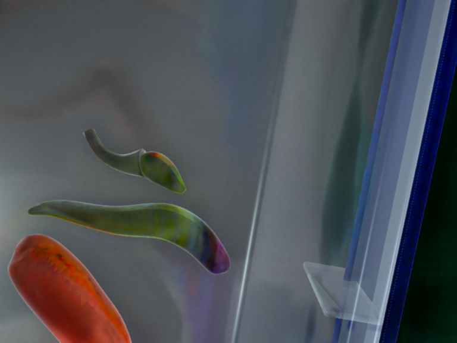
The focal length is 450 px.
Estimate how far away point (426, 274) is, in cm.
15.8
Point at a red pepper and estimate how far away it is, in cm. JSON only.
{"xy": [51, 264], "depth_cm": 20.3}
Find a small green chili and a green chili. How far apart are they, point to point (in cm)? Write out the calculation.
Small green chili: pixel (152, 164), depth ≈ 20.8 cm
Green chili: pixel (155, 214), depth ≈ 20.9 cm
Difference across the image ≈ 2.3 cm
Depth difference = 20.9 - 20.8 = 0.1 cm
Straight-line distance = √(difference across the image² + depth difference²) = √(2.3² + 0.1²) = 2.3 cm
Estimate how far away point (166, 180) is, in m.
0.21
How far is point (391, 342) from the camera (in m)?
0.16
